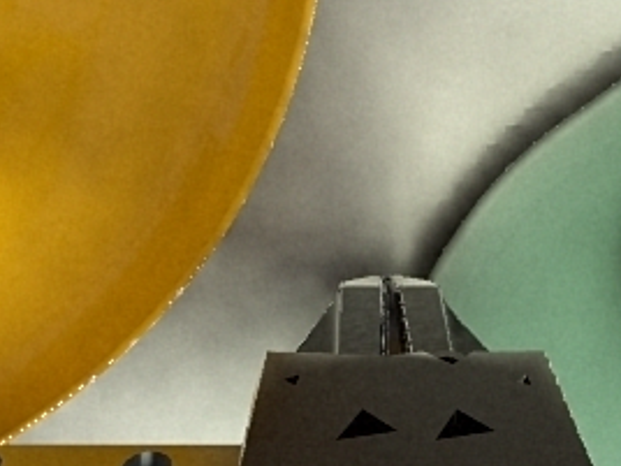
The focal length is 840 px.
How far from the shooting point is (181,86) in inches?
5.48

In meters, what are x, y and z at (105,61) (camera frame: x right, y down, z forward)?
(-0.033, -0.028, 0.138)

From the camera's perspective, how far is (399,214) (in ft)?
0.58

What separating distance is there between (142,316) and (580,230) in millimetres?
100

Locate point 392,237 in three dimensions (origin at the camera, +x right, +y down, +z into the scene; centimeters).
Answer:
(1.8, 0.1, 18.0)

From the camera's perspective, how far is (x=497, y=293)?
184 mm

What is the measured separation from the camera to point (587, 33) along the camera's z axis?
0.576 feet

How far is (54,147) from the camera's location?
141mm

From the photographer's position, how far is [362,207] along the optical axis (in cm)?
17.4

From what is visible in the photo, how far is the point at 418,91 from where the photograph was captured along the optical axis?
0.548ft

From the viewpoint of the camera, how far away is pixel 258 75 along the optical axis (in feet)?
0.44

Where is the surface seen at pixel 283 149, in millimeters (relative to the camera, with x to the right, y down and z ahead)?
(-5, -16, 162)

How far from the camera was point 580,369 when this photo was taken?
8.01 inches
